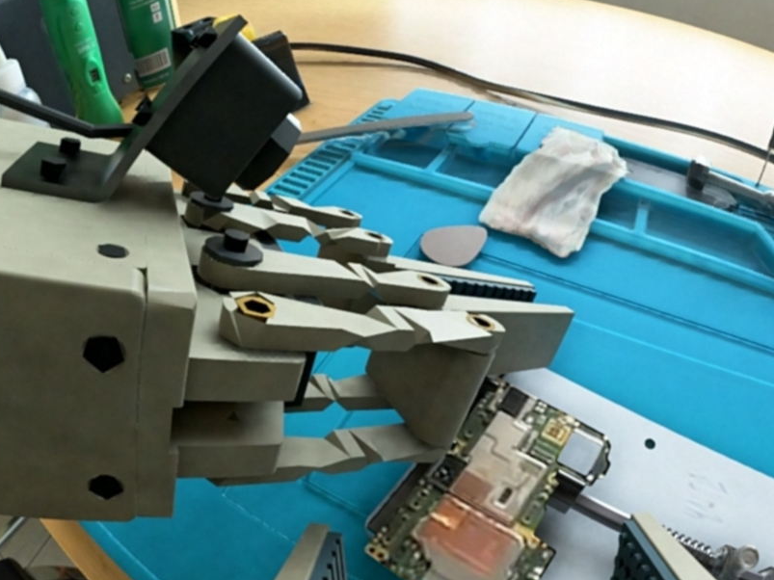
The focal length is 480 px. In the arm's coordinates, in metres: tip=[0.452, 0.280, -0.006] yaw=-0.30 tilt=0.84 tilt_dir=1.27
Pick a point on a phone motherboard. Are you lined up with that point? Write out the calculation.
Phone motherboard: pixel (436, 542)
Where the gripper would land if lowered vertically: (476, 564)
Gap right in the image ~ -0.010 m
Gap up in the image ~ 0.006 m
Image right, in the arm's axes = (cos(yaw), sin(yaw)) = (cos(-0.30), sin(-0.30)) = (0.955, -0.296)
Image up, in the arm's axes = (-sin(yaw), cos(yaw)) = (0.296, 0.955)
Move = gap right * image right + gap up * image up = -0.010 * (0.955, -0.296) + 0.006 * (0.296, 0.955) = (-0.008, 0.009) m
New position = tip + move = (0.452, 0.280) + (-0.008, 0.009) = (0.444, 0.289) m
Length of the move = sqrt((-0.008)**2 + 0.009**2) = 0.012 m
Lined up (within 0.02 m)? 0.012 < 0.02, so yes
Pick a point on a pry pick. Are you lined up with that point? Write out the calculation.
Pry pick: pixel (462, 248)
Where the gripper would land if lowered vertically: (476, 564)
Gap right in the image ~ 0.002 m
Gap up in the image ~ 0.132 m
Image right, in the arm's axes = (cos(yaw), sin(yaw)) = (cos(-0.30), sin(-0.30)) = (0.955, -0.296)
Image up, in the arm's axes = (-sin(yaw), cos(yaw)) = (0.296, 0.955)
Move = gap right * image right + gap up * image up = 0.002 * (0.955, -0.296) + 0.132 * (0.296, 0.955) = (0.041, 0.125) m
New position = tip + move = (0.452, 0.280) + (0.041, 0.125) = (0.493, 0.405) m
Length of the move = sqrt(0.041**2 + 0.125**2) = 0.132 m
Lined up (within 0.02 m)? 0.132 >= 0.02, so no
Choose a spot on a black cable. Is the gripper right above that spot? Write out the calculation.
Black cable: pixel (468, 78)
Where the gripper would land if lowered vertically: (476, 564)
Gap right in the image ~ 0.016 m
Gap up in the image ~ 0.328 m
Image right, in the arm's axes = (cos(yaw), sin(yaw)) = (cos(-0.30), sin(-0.30)) = (0.955, -0.296)
Image up, in the arm's axes = (-sin(yaw), cos(yaw)) = (0.296, 0.955)
Move = gap right * image right + gap up * image up = 0.016 * (0.955, -0.296) + 0.328 * (0.296, 0.955) = (0.112, 0.309) m
New position = tip + move = (0.452, 0.280) + (0.112, 0.309) = (0.564, 0.589) m
Length of the move = sqrt(0.112**2 + 0.309**2) = 0.329 m
Lined up (within 0.02 m)? 0.329 >= 0.02, so no
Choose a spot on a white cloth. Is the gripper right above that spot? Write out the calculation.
White cloth: pixel (533, 192)
Where the gripper would land if lowered vertically: (476, 564)
Gap right in the image ~ 0.037 m
Gap up in the image ~ 0.167 m
Image right, in the arm's axes = (cos(yaw), sin(yaw)) = (cos(-0.30), sin(-0.30)) = (0.955, -0.296)
Image up, in the arm's axes = (-sin(yaw), cos(yaw)) = (0.296, 0.955)
Move = gap right * image right + gap up * image up = 0.037 * (0.955, -0.296) + 0.167 * (0.296, 0.955) = (0.085, 0.149) m
New position = tip + move = (0.452, 0.280) + (0.085, 0.149) = (0.537, 0.429) m
Length of the move = sqrt(0.085**2 + 0.149**2) = 0.172 m
Lined up (within 0.02 m)? 0.172 >= 0.02, so no
